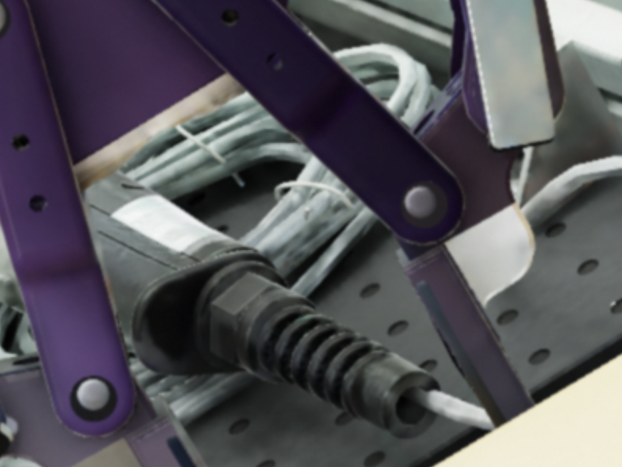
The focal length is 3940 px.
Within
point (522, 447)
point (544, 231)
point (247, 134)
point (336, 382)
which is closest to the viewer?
point (522, 447)

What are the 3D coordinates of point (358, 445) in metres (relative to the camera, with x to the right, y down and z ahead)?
(0.012, 0.055, 1.028)

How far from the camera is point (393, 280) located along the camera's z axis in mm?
1085

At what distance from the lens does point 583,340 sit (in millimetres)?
1018

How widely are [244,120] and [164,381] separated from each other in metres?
0.107

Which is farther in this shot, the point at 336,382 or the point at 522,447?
the point at 336,382

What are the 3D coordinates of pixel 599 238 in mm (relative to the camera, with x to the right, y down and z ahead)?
(77, 1, 1053)

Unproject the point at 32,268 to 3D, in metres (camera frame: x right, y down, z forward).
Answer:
(-0.040, 0.005, 0.559)

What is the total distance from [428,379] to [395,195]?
42.6cm

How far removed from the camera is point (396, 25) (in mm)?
1168

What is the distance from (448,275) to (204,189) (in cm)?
61.0

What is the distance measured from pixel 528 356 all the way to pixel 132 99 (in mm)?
471

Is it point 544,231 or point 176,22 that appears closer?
point 176,22

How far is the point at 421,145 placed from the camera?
565 millimetres

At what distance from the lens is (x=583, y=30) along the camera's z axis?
1.062 meters

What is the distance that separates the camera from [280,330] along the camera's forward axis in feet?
3.371

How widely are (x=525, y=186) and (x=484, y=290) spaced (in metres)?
0.494

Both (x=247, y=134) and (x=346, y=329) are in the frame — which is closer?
(x=346, y=329)

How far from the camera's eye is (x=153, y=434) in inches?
22.39

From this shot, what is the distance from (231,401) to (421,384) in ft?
0.330

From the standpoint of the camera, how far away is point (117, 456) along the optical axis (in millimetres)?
572

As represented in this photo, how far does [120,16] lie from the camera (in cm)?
56.1

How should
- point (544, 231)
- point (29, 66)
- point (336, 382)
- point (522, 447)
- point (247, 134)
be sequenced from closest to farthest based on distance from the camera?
point (522, 447) < point (29, 66) < point (336, 382) < point (544, 231) < point (247, 134)
